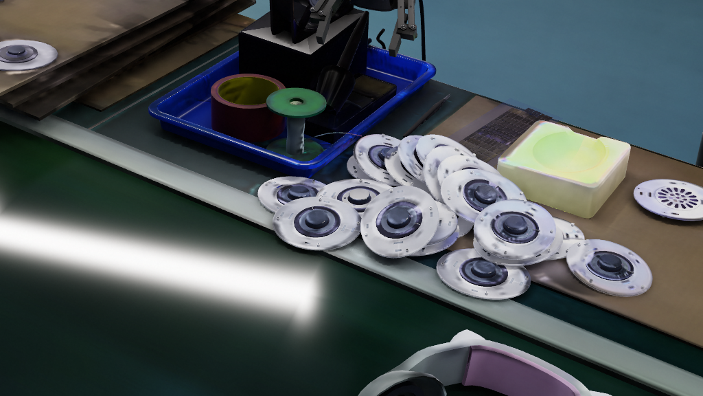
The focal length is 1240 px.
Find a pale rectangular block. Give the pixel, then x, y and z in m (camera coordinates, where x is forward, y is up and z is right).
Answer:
(535, 161), at (1.413, 0.042, 0.210)

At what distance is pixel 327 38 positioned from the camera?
5.096 ft

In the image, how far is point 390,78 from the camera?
65.31 inches

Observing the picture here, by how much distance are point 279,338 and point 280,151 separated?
0.34m

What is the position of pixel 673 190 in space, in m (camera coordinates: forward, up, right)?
(1.426, 0.008, 0.371)

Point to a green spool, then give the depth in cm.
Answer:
(298, 100), 144.9 cm

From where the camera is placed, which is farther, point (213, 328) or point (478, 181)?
point (478, 181)

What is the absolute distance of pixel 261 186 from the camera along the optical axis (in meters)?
1.41

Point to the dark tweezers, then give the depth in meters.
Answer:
[423,119], 1.563 meters

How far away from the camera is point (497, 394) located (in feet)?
3.73

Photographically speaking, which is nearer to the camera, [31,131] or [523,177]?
[523,177]

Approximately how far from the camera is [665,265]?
131.6cm

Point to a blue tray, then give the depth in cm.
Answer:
(194, 97), 157.1 cm

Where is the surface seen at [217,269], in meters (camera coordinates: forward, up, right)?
(1.282, -0.074, -0.138)

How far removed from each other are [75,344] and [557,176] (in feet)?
1.84

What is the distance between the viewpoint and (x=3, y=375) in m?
1.13

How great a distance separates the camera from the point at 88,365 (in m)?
1.15

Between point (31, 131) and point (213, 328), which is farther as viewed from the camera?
point (31, 131)

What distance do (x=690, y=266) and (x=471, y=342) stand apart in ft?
1.06

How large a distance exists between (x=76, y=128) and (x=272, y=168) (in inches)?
9.94

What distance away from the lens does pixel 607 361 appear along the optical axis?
1.18m
